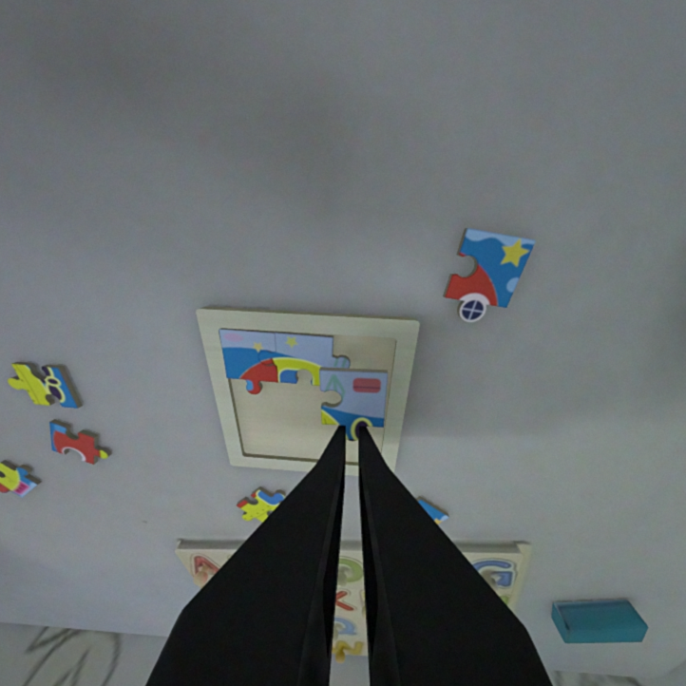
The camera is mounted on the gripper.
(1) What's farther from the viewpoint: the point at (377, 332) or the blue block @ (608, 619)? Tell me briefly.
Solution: Farther: the blue block @ (608, 619)
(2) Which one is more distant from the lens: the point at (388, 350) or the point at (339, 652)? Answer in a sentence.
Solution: The point at (339, 652) is the farther one.
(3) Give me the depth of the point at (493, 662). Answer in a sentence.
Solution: It's about 2.8cm away.
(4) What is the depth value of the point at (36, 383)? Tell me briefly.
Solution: Roughly 13.5cm from the viewpoint.
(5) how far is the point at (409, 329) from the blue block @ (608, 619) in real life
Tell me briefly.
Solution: Estimated: 31.0cm.
